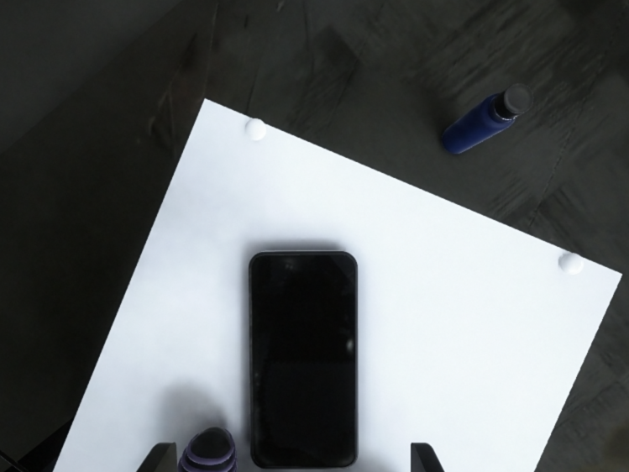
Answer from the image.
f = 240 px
Prompt: Going by depth from the camera, is the dark blue bottle at (511, 98) the nearer one relative to the spot at pixel (469, 156)?
Response: Yes.

Prompt: Range to the spot at pixel (85, 206)?
Response: About 75.9 cm.

Prompt: Tell me the distance from the viewpoint to the spot at pixel (140, 67).
Response: About 75.5 cm.

Prompt: Which is nearer to us in this shot, the spot at pixel (278, 364) or the spot at pixel (482, 76)?
Response: The spot at pixel (278, 364).

Prompt: Give me the depth of the spot at pixel (210, 46).
Response: About 75.6 cm.

Prompt: Say the depth of the spot at pixel (520, 25).
Response: About 76.2 cm.

